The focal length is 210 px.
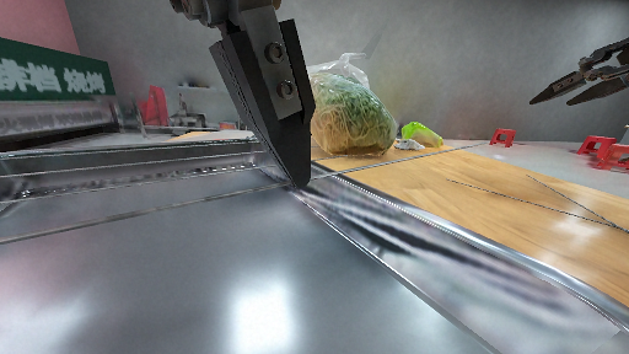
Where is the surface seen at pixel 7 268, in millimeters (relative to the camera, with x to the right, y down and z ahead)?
(-191, 57, 129)

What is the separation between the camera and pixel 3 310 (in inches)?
4.13

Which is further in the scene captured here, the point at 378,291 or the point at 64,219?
the point at 64,219

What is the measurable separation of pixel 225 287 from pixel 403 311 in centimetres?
10.4

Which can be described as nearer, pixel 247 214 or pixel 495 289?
pixel 495 289

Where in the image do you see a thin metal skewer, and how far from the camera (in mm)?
[145,212], 64 mm

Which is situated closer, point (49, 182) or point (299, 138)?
point (299, 138)

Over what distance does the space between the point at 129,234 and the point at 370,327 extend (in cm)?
18.9

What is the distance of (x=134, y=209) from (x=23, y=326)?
0.115m

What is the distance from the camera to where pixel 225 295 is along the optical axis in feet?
0.390

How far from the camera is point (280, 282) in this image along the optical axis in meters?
0.129

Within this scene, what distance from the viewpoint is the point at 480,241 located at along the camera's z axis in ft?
0.358

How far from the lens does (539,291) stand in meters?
0.089

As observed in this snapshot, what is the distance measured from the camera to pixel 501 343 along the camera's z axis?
98mm

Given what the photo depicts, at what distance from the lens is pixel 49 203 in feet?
0.665

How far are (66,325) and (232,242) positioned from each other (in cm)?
8.6

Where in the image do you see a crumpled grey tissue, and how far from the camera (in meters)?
(412,145), 0.515 meters

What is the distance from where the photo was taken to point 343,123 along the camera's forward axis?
40.9cm

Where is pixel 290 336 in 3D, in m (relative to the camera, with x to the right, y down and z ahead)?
(-0.012, 0.077, 0.100)
